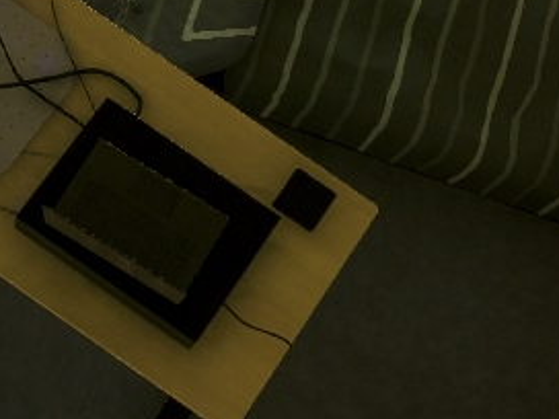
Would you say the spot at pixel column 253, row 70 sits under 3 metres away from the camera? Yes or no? no
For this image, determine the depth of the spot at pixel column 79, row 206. about 2.95 metres
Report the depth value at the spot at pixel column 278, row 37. about 3.87 metres
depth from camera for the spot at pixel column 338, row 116 about 3.90 metres
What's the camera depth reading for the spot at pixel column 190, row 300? about 2.96 metres
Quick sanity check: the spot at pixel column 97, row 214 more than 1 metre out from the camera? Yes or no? yes
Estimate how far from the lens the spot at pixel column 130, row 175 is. about 3.00 metres
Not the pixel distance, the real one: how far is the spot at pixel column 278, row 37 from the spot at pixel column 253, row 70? about 0.13 metres
